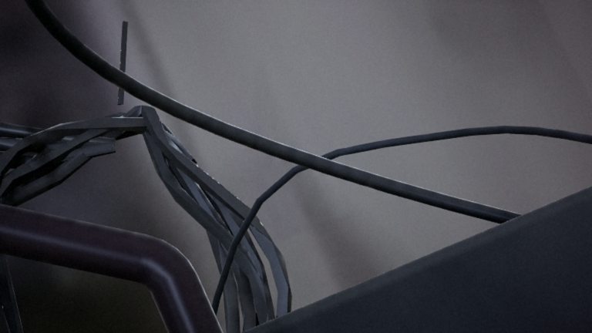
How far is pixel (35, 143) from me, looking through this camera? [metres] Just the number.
1.08
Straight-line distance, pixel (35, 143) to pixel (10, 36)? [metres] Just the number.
0.29
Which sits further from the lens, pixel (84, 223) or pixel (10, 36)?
pixel (10, 36)
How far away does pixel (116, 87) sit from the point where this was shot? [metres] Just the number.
1.35
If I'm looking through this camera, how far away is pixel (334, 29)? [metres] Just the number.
1.37
